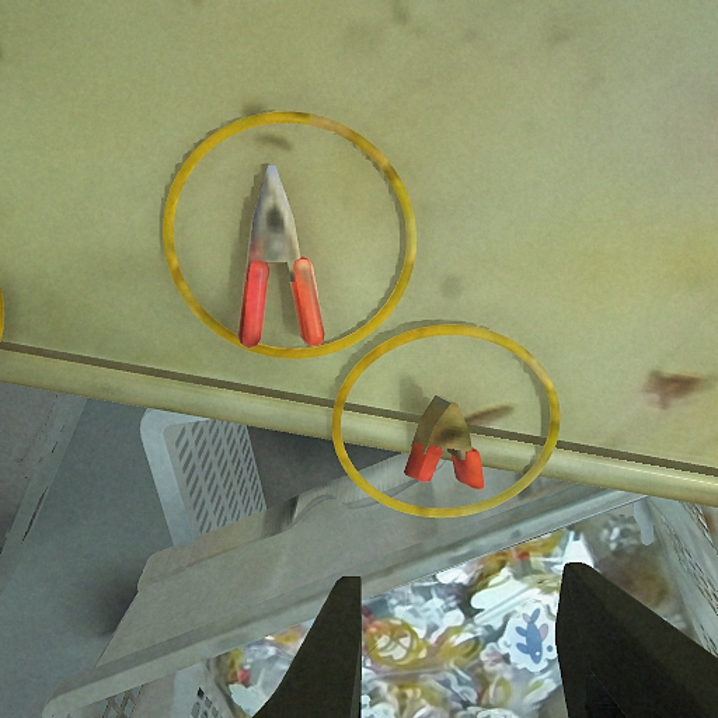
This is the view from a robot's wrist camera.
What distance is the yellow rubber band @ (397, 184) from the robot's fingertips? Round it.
7 cm away.

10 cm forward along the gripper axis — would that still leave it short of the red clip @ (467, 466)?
no

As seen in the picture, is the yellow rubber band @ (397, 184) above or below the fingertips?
The yellow rubber band @ (397, 184) appears above the fingertips in the picture.

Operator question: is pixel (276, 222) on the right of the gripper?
no

